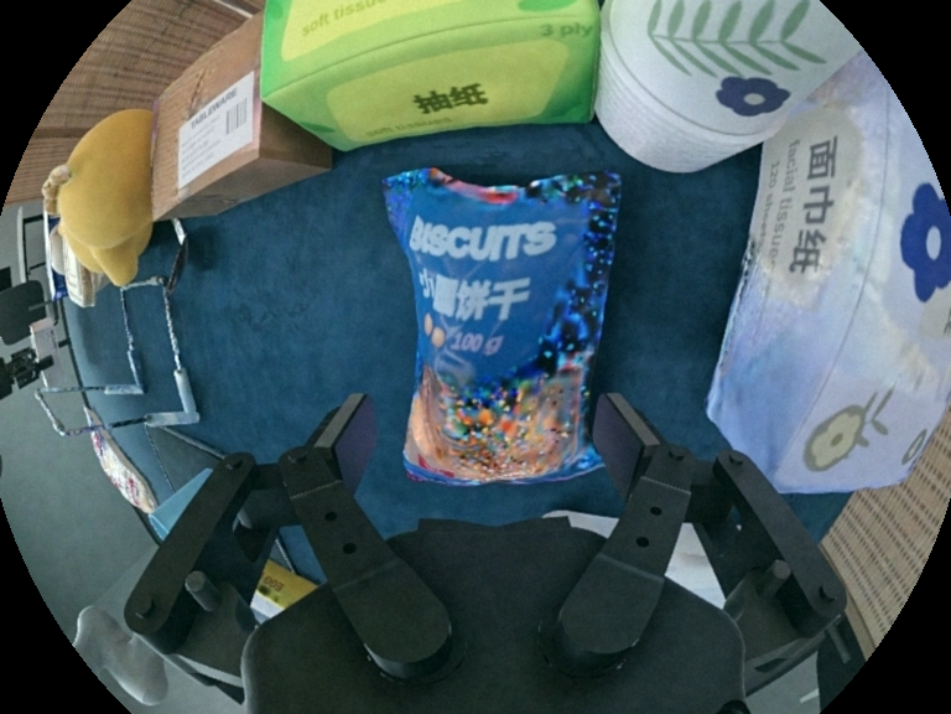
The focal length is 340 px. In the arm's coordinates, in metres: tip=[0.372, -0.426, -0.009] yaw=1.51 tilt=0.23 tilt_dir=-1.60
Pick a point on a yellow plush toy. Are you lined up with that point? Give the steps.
Yellow plush toy: pixel (125, 215)
Spot straight below the gripper: (490, 400)
Gap right in the picture ≈ -0.239 m
Gap up in the picture ≈ 0.110 m
Picture right, in the arm's axes = (cos(yaw), sin(yaw)) = (cos(1.51), sin(1.51)) = (0.061, 0.998)
Picture up, in the arm's axes = (-sin(yaw), cos(yaw)) = (-0.998, 0.061)
Move = gap right × picture right + gap up × picture up = -0.239 × (0.061, 0.998) + 0.110 × (-0.998, 0.061) = (-0.124, -0.232) m
Target = tip + move = (0.372, -0.426) + (-0.124, -0.232) = (0.248, -0.658) m
Length of the move = √((-0.124)² + (-0.232)²) = 0.263 m
Lined up (within 0.02 m)? 0.263 ≥ 0.02, so no
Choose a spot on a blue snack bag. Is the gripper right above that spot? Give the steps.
Blue snack bag: pixel (528, 392)
Spot straight below the gripper: (490, 400)
Gap right in the picture ≈ 0.015 m
Gap up in the picture ≈ 0.002 m
Picture right, in the arm's axes = (cos(yaw), sin(yaw)) = (cos(1.51), sin(1.51)) = (0.061, 0.998)
Picture up, in the arm's axes = (-sin(yaw), cos(yaw)) = (-0.998, 0.061)
Move = gap right × picture right + gap up × picture up = 0.015 × (0.061, 0.998) + 0.002 × (-0.998, 0.061) = (-0.001, 0.015) m
Target = tip + move = (0.372, -0.426) + (-0.001, 0.015) = (0.371, -0.411) m
Length of the move = √((-0.001)² + 0.015²) = 0.015 m
Lined up (within 0.02 m)? 0.015 < 0.02, so yes
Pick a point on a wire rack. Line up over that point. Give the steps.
Wire rack: pixel (176, 418)
Spot straight below the gripper: (490, 400)
Gap right in the picture ≈ -0.314 m
Gap up in the picture ≈ -0.077 m
Picture right, in the arm's axes = (cos(yaw), sin(yaw)) = (cos(1.51), sin(1.51)) = (0.061, 0.998)
Picture up, in the arm's axes = (-sin(yaw), cos(yaw)) = (-0.998, 0.061)
Move = gap right × picture right + gap up × picture up = -0.314 × (0.061, 0.998) + (-0.077) × (-0.998, 0.061) = (0.058, -0.318) m
Target = tip + move = (0.372, -0.426) + (0.058, -0.318) = (0.430, -0.744) m
Length of the move = √(0.058² + (-0.318)²) = 0.323 m
Lined up already (within 0.02 m)? 0.323 ≥ 0.02, so no
